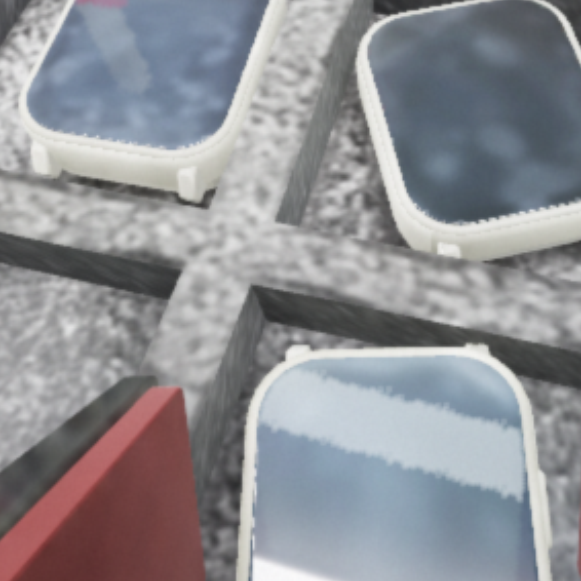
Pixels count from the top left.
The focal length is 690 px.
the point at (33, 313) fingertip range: 7 cm
